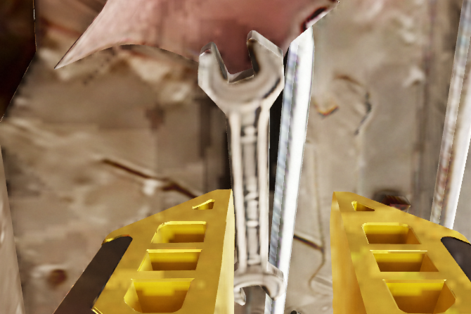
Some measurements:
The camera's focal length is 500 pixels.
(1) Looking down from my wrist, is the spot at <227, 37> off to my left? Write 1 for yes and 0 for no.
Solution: 1
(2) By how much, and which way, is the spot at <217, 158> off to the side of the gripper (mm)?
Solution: Left by 19 mm
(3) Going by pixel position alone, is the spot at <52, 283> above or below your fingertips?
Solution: Below
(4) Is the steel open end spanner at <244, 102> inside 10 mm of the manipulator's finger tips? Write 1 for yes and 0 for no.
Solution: 0
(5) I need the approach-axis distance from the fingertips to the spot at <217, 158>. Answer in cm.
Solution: 2 cm
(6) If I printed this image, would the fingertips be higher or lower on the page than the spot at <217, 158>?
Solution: Lower
